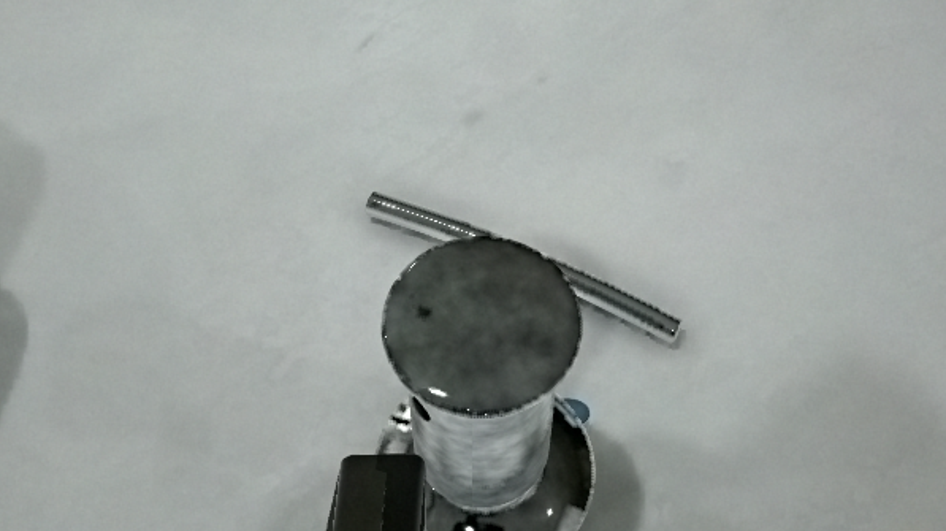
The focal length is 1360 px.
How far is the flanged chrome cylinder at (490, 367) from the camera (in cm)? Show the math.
Physical span ≈ 3.4 cm
Endpoints: (407, 392), (581, 341)
Span in the image = sqrt((581 - 407)^2 + (392 - 341)^2) = 181 px
Distance = focal length * physical span / span in the image = 1360 * 3.4 / 181 = 25.5 cm
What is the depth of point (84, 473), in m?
0.32
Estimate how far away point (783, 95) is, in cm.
37.8
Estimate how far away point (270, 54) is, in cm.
38.7
